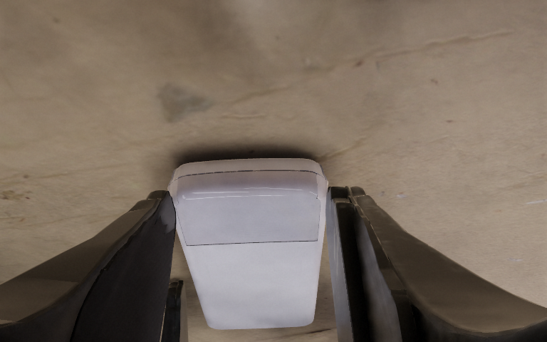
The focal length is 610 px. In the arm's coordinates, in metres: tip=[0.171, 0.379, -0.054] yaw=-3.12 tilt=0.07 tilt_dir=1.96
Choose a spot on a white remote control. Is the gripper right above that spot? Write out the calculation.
White remote control: at (243, 294)
Where the gripper would land: (248, 51)
Error right in the image ~ -0.010 m
Error up in the image ~ -0.132 m
Image right, in the arm's axes = (cos(yaw), sin(yaw)) = (cos(-3.12), sin(-3.12)) = (-1.000, -0.022)
Image up, in the arm's axes = (-sin(yaw), cos(yaw)) = (0.022, -1.000)
Move = error right * image right + error up * image up = -0.010 * (-1.000, -0.022) + (-0.132) * (0.022, -1.000) = (0.007, 0.132) m
Target = tip + move = (0.171, 0.379) + (0.007, 0.132) = (0.178, 0.511) m
Length of the move = sqrt(0.007**2 + 0.132**2) = 0.132 m
Lined up (within 0.02 m)? 0.132 >= 0.02, so no
